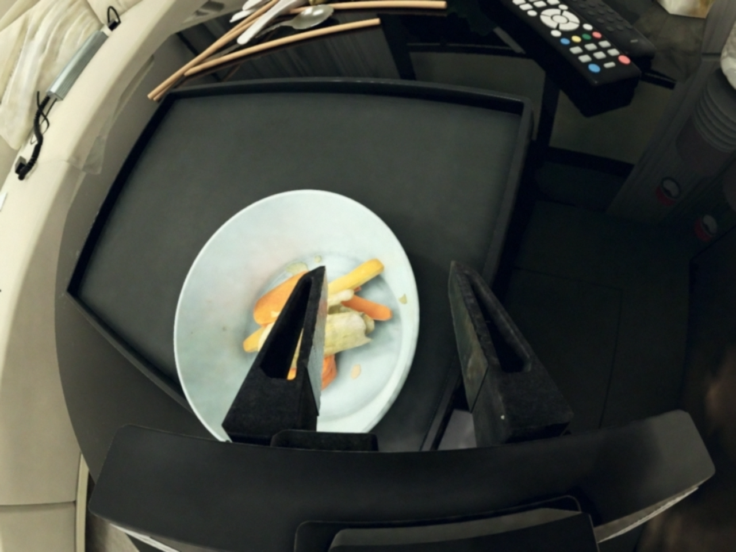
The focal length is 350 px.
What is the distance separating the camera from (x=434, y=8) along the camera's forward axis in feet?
0.82

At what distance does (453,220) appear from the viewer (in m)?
0.18

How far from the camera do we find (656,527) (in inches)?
4.11

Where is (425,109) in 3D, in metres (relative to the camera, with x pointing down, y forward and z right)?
(-0.106, 0.208, 0.037)

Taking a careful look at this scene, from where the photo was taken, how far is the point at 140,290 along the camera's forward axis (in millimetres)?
237

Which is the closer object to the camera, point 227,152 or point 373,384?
point 373,384

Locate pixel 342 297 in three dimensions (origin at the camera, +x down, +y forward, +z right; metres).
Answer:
(0.010, 0.157, -0.011)

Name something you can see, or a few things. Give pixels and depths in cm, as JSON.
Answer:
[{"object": "black remote control", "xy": [594, 70], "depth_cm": 16.8}, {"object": "wooden chopstick", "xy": [362, 5], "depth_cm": 27.3}, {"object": "metal spoon", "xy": [318, 16], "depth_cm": 29.0}]

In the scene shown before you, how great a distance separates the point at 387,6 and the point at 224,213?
9.54 inches

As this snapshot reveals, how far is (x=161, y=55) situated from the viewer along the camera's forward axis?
0.40 meters

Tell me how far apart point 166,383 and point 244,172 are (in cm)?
15.3

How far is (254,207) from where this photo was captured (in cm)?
16.1

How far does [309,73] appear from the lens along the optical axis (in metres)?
0.26

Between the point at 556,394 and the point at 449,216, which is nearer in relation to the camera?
the point at 556,394

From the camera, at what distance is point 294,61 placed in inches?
10.88

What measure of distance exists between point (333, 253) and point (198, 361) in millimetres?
91

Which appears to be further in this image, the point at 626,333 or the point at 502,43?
the point at 502,43

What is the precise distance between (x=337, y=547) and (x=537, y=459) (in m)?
0.04
